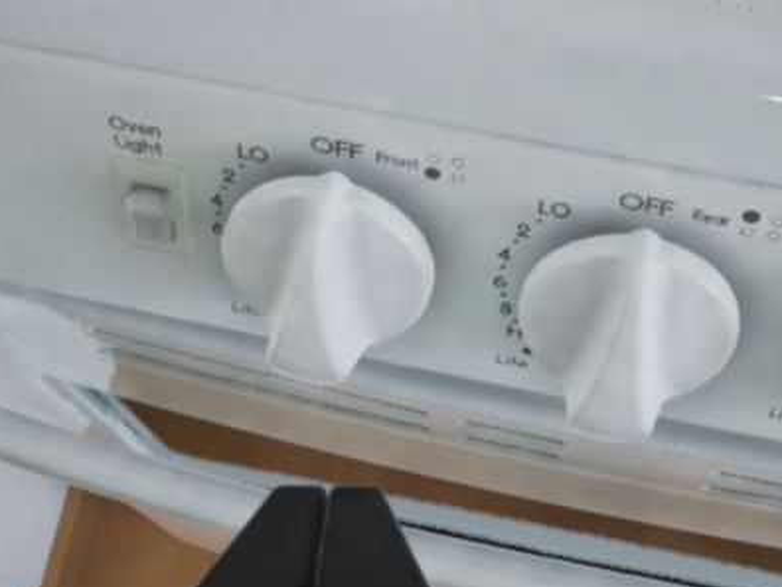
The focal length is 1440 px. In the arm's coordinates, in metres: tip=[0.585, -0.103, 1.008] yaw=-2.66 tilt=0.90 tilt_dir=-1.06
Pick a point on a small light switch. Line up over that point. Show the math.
Small light switch: at (155, 210)
Going straight down, the gripper lands: below the picture
Gap right in the picture ~ -0.068 m
Gap up in the picture ~ 0.110 m
Picture right, in the arm's axes = (cos(yaw), sin(yaw)) = (cos(-2.66), sin(-2.66)) = (-0.886, -0.463)
Picture up, in the arm's axes = (-sin(yaw), cos(yaw)) = (0.463, -0.886)
Move = gap right * picture right + gap up * picture up = -0.068 * (-0.886, -0.463) + 0.110 * (0.463, -0.886) = (0.111, -0.066) m
New position = tip + move = (0.585, -0.103) + (0.111, -0.066) = (0.696, -0.169) m
Distance to move = sqrt(0.111**2 + (-0.066)**2) = 0.129 m
Lined up already (within 0.02 m)? 0.129 >= 0.02, so no
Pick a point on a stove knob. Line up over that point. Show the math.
Stove knob: at (597, 319)
Going straight down, the gripper lands: below the picture
Gap right in the picture ~ 0.037 m
Gap up in the picture ~ 0.079 m
Picture right, in the arm's axes = (cos(yaw), sin(yaw)) = (cos(-2.66), sin(-2.66)) = (-0.886, -0.463)
Picture up, in the arm's axes = (-sin(yaw), cos(yaw)) = (0.463, -0.886)
Move = gap right * picture right + gap up * picture up = 0.037 * (-0.886, -0.463) + 0.079 * (0.463, -0.886) = (0.004, -0.087) m
New position = tip + move = (0.585, -0.103) + (0.004, -0.087) = (0.589, -0.190) m
Distance to move = sqrt(0.004**2 + (-0.087)**2) = 0.087 m
Lined up already (within 0.02 m)? 0.087 >= 0.02, so no
